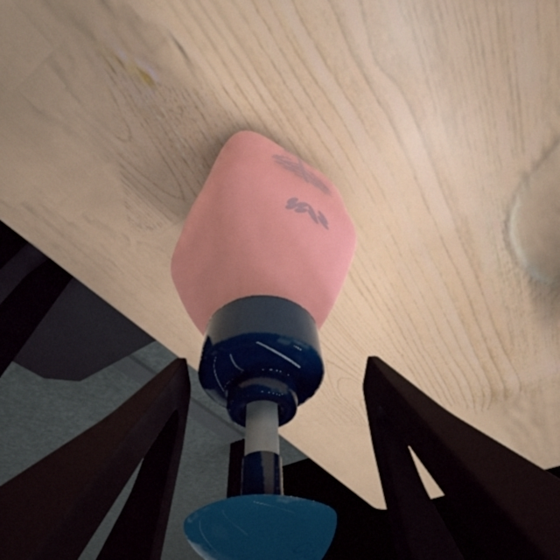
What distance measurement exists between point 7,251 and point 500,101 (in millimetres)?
698

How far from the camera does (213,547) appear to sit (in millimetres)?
65

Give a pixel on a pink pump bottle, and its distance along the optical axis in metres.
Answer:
(256, 249), 0.108 metres

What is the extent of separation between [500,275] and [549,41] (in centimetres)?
14.2

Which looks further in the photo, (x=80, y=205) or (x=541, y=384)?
(x=541, y=384)

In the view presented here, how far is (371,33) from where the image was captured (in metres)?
0.16

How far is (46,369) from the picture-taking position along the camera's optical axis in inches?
33.37

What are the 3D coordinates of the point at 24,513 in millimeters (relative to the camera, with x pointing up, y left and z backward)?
(-31, 34, -46)

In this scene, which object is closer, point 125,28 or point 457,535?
point 125,28

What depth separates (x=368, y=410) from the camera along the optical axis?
10.3 cm

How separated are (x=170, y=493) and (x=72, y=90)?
0.591 feet

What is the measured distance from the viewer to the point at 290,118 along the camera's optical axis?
17.7 cm

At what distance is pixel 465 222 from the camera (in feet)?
0.72

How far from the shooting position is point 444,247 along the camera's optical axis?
0.23 m

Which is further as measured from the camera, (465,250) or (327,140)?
(465,250)

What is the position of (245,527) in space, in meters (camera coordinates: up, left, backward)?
(-0.044, 0.006, -0.062)

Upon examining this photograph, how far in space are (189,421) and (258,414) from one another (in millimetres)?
1527

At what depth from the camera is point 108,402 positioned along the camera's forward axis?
53.00 inches
